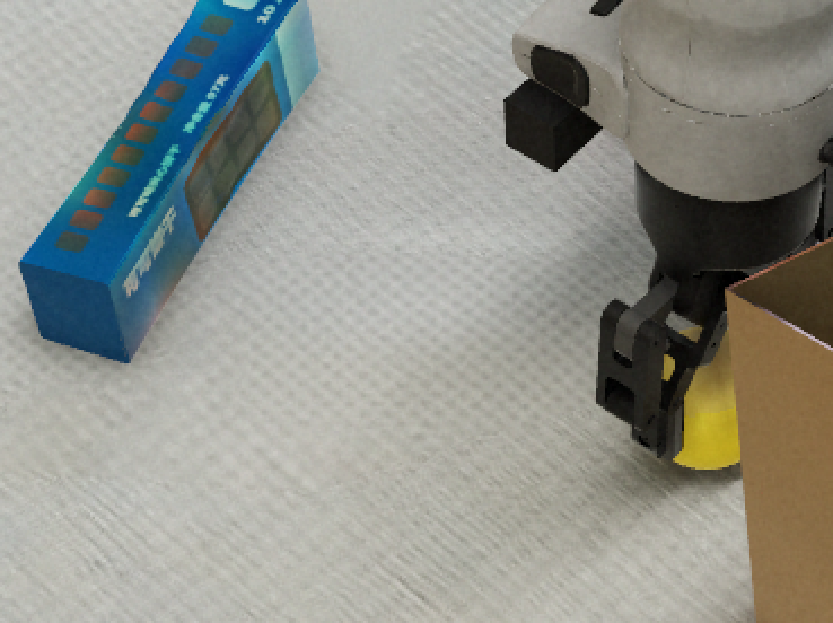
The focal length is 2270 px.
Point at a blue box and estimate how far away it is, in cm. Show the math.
Location: (188, 141)
Endpoints: (118, 126), (232, 200)
Size in pixels = sqrt((232 - 118)**2 + (200 - 126)**2) = 136 px
True size ~ 6.8 cm
Distance = focal length * true size / size in pixels = 2270 * 6.8 / 136 = 113.5 cm
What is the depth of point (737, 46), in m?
0.797
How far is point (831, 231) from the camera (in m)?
0.997
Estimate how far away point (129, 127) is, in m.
1.073
